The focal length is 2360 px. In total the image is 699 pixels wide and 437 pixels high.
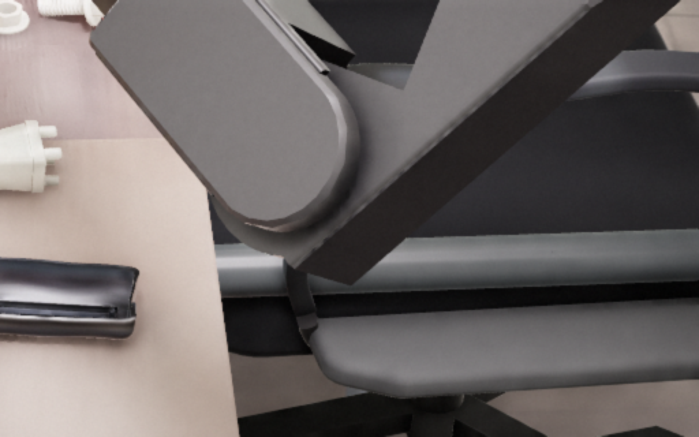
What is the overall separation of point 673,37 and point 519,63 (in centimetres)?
195.8

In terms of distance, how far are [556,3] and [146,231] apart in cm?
48.7

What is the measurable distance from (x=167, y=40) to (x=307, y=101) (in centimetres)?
9.1

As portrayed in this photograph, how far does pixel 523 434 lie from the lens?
89.61 inches

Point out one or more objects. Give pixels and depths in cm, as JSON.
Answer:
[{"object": "small black case", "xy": [101, 302], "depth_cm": 147.0}]

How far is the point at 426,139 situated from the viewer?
1135mm

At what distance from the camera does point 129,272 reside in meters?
1.466

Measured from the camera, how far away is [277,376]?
2.484 metres

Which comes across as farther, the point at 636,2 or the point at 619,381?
the point at 619,381

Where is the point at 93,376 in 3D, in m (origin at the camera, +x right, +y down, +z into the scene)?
(-0.155, 0.095, 1.422)

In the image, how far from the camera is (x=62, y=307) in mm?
1459

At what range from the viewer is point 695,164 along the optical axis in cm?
205.5

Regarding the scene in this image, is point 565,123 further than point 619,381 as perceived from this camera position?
Yes

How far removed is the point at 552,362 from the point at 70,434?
0.575 meters

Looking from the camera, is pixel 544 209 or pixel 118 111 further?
pixel 544 209

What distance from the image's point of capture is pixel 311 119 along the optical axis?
114.3 centimetres

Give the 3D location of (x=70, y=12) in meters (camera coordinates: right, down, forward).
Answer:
(-0.202, -0.149, 1.703)

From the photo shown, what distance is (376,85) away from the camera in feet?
3.783
